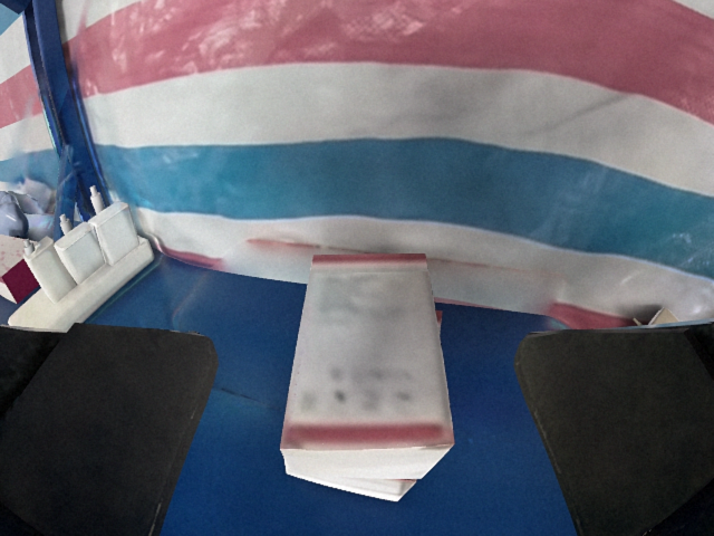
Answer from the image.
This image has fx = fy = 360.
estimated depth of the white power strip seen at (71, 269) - 269 mm.
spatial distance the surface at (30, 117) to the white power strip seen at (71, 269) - 336 mm.
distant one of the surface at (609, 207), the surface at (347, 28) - The surface at (609, 207).
